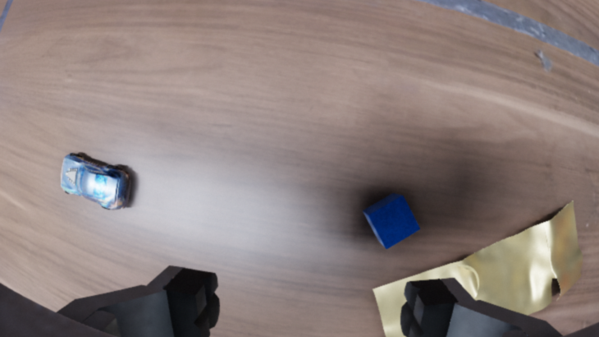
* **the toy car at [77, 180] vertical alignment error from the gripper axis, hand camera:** up by 0.5 inches
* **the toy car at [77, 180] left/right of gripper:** left
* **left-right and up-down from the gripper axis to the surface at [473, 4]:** right by 5.3 inches and up by 6.3 inches
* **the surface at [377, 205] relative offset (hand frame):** right by 1.6 inches, up by 0.1 inches and forward by 4.4 inches
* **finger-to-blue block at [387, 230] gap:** 4.2 inches
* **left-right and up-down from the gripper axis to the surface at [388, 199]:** right by 1.9 inches and up by 0.2 inches
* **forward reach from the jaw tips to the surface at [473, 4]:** 5.7 inches
